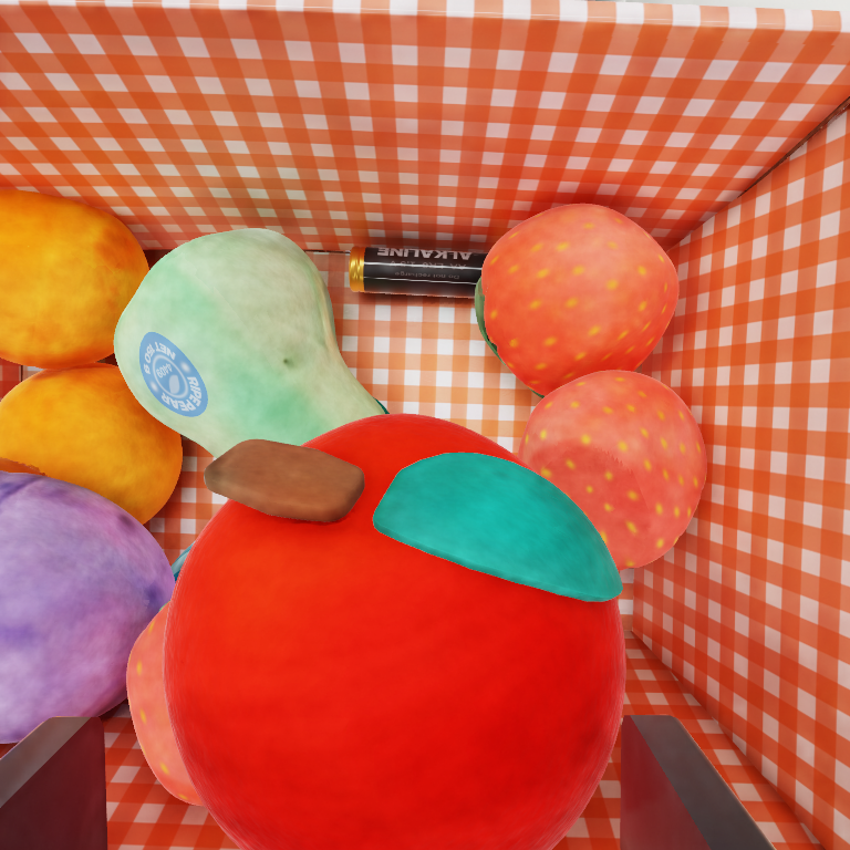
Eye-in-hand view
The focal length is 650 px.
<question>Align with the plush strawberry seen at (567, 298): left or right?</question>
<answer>Right</answer>
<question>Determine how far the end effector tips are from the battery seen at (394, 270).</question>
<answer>14.7cm</answer>
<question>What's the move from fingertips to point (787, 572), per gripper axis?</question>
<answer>9.2cm to the right / 0.8cm up / 6.4cm forward</answer>
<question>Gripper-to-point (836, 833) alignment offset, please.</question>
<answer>9.4cm to the right / 4.3cm down</answer>
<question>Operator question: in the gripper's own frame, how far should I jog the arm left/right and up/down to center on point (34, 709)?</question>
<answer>8.2cm to the left / 2.3cm down</answer>
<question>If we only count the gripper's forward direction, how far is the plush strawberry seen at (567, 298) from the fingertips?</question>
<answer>7.9cm</answer>
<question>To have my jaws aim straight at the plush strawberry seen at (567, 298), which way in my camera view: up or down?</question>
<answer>Up</answer>
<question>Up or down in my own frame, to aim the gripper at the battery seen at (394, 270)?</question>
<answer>Up</answer>
